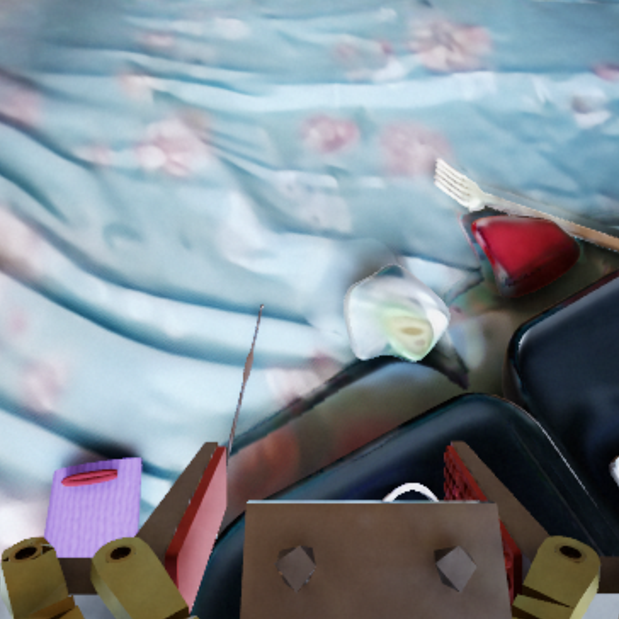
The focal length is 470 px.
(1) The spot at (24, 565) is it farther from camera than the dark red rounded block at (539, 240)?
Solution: no
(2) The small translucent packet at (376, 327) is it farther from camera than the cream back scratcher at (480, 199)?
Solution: no
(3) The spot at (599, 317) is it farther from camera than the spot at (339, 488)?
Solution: yes
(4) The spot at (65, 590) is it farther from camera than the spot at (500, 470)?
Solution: no
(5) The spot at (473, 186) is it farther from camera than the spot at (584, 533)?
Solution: yes
